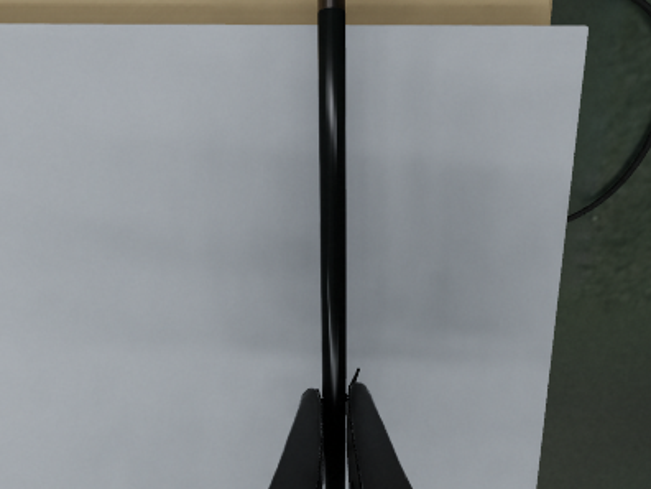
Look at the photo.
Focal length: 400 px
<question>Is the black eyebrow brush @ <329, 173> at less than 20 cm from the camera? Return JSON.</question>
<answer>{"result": true}</answer>
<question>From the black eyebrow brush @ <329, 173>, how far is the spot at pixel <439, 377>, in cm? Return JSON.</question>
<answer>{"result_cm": 8.8}</answer>
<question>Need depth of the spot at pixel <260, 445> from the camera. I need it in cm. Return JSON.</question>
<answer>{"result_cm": 14.3}</answer>
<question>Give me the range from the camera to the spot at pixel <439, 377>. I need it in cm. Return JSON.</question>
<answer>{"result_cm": 13.6}</answer>
